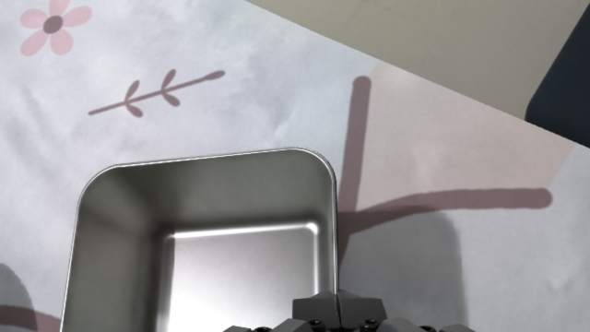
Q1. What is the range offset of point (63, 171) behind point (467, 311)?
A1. 7.6 centimeters

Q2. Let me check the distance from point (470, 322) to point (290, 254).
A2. 8.3 centimeters

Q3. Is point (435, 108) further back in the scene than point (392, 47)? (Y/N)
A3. N

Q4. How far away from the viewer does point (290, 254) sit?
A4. 27.0 centimeters

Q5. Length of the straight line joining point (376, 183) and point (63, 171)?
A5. 17.2 centimeters

